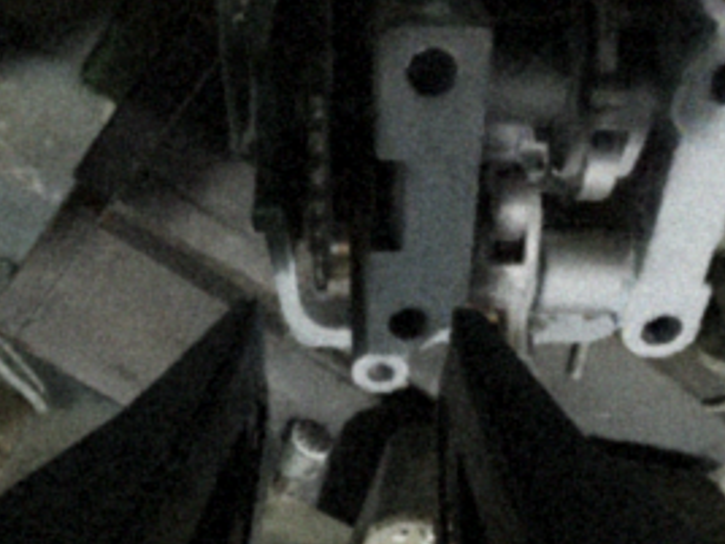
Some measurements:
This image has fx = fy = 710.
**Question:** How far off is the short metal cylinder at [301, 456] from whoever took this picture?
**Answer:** 11.9 inches

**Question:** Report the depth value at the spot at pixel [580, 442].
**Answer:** 2.7 inches

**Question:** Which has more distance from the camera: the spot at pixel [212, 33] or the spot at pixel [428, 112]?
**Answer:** the spot at pixel [212, 33]

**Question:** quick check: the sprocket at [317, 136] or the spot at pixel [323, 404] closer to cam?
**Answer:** the sprocket at [317, 136]

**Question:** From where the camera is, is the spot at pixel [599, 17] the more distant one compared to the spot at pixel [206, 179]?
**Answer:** no

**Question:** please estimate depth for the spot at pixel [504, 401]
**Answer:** 2.9 inches

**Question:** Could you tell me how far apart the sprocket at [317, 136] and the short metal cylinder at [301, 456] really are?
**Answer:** 8.0 inches

